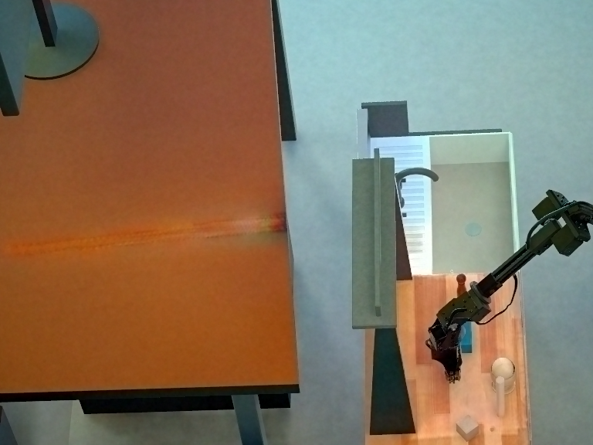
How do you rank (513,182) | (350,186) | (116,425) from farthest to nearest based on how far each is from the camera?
(350,186)
(116,425)
(513,182)

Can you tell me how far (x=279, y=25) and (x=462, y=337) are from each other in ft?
3.27

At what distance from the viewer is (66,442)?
13.925 feet

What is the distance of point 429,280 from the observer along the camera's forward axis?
3.76 meters

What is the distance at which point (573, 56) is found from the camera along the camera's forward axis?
4755mm

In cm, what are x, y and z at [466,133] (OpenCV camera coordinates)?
(34.1, -17.8, 395.8)

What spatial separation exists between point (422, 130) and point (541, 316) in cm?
59.1

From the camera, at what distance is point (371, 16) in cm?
488.8

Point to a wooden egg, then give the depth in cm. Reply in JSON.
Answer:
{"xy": [503, 364], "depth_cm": 354.1}

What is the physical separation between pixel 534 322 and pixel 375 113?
69.5 centimetres

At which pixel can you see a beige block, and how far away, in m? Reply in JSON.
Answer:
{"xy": [470, 425], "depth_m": 3.529}

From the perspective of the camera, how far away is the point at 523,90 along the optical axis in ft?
15.44

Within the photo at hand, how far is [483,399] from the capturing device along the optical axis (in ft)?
11.79

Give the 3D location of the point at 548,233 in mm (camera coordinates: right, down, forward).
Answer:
(427, 19, 3350)

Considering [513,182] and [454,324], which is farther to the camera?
[513,182]

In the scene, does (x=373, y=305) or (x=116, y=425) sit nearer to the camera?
(x=373, y=305)

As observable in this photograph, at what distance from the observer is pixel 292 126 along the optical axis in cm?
463.1

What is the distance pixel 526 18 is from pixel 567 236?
1606 mm

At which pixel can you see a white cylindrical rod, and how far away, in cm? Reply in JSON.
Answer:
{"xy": [501, 401], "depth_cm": 351.9}

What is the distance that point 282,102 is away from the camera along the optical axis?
14.962 feet
